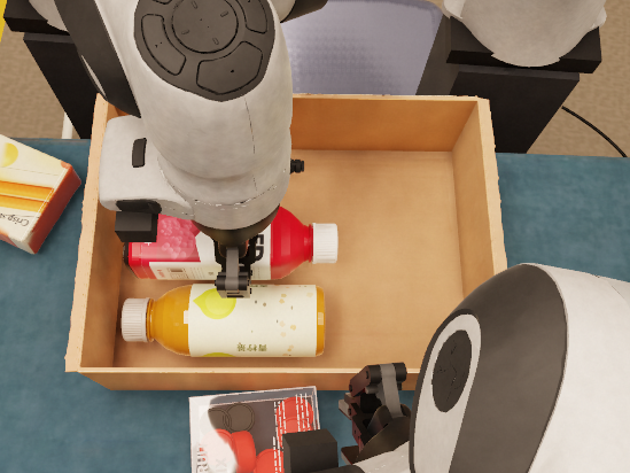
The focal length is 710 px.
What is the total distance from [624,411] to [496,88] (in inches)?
25.99

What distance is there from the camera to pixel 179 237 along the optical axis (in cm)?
62.3

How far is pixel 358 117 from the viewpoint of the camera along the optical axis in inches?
27.40

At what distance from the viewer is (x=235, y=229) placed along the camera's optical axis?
0.509 meters

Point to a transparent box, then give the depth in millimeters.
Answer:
(227, 460), 590 millimeters

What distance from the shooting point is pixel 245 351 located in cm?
64.2

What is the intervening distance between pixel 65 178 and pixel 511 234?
0.461 meters

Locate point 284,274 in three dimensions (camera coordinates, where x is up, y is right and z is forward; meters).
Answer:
(-0.036, -0.029, 0.658)

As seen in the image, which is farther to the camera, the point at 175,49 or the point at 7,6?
the point at 7,6

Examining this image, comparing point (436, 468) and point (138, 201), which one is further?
point (138, 201)

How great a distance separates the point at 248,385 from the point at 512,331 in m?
0.428

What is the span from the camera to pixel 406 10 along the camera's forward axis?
138.3 cm

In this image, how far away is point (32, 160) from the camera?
705 mm

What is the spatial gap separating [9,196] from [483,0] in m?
0.530

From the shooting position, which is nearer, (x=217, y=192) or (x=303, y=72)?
(x=217, y=192)

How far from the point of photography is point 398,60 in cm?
134.1

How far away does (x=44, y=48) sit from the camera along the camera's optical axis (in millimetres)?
815

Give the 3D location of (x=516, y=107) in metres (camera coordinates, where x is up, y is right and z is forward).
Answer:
(0.161, 0.251, 0.879)

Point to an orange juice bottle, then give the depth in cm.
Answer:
(271,326), 63.1 cm
